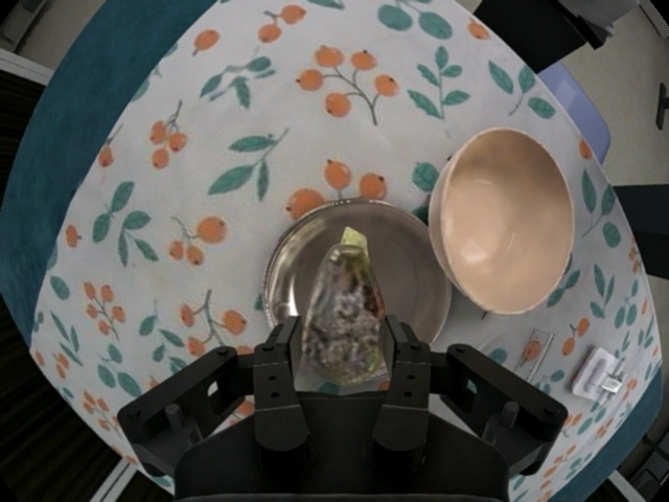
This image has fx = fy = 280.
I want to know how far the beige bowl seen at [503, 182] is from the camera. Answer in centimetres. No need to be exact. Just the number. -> 19
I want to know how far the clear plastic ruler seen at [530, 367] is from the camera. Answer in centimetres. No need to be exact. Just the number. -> 22
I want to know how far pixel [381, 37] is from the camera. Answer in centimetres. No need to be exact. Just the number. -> 18
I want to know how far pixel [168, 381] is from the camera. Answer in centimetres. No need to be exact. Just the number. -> 8
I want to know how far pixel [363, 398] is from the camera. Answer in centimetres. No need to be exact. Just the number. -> 8
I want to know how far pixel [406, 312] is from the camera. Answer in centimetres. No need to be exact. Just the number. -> 21
